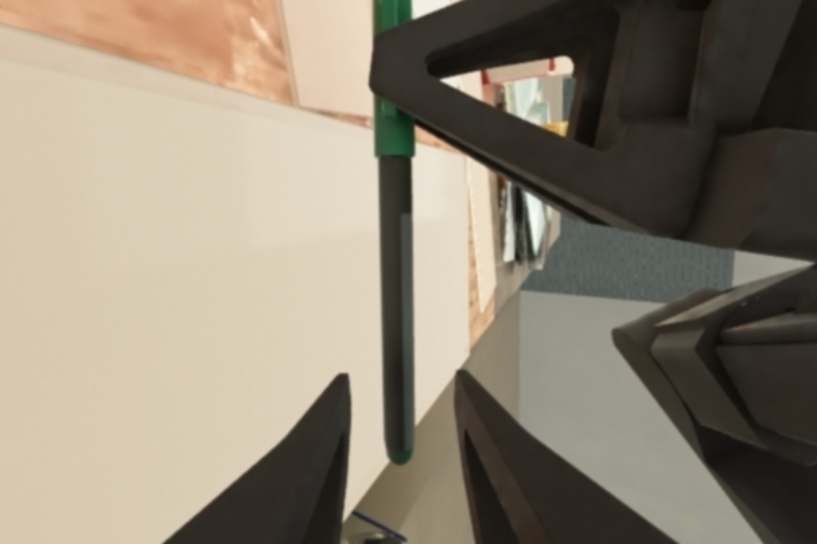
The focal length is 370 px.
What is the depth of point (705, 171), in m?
0.071
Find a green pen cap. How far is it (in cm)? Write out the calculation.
Position in the image: (388, 124)
Edges: (394, 105), (394, 155)
Size in the image = 155 − 105 = 50 px
Physical size ≈ 1.3 cm
Depth = focal length × physical size / size in the image = 370 × 1.3 / 50 = 9.6 cm
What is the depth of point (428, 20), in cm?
9.0
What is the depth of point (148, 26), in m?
0.126
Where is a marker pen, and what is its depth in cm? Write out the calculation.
Position in the image: (397, 274)
Edges: (394, 156), (401, 465)
Size in the image = √((401 − 394)² + (465 − 156)²) = 309 px
Physical size ≈ 9.2 cm
Depth = focal length × physical size / size in the image = 370 × 9.2 / 309 = 11.0 cm
